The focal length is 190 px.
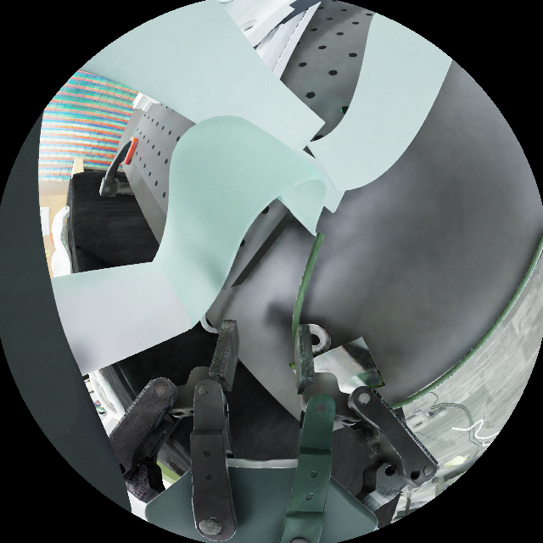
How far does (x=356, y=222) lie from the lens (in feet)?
0.313

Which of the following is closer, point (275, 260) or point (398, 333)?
point (398, 333)

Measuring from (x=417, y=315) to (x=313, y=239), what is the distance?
7.5 cm

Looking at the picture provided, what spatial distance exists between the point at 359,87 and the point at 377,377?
6.13 inches

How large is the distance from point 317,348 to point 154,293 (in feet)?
0.319

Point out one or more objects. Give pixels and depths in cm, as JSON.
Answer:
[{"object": "washer", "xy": [326, 342], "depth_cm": 10.9}]

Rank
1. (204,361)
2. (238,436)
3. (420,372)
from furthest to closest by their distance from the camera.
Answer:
(204,361) > (238,436) > (420,372)

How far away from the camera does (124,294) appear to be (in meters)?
0.050

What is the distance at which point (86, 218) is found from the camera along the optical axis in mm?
209

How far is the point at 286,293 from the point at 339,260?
0.040 metres

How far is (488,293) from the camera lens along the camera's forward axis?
0.059m

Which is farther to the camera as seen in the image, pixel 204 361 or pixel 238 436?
pixel 204 361

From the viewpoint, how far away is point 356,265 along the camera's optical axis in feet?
0.324

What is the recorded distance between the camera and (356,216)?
9.5 centimetres

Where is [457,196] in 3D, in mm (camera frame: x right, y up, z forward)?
(101, 41, 64)

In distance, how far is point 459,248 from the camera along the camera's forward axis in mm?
68

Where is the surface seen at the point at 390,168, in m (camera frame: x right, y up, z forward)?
(0.065, 0.056, 0.081)

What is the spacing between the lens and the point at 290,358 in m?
0.126
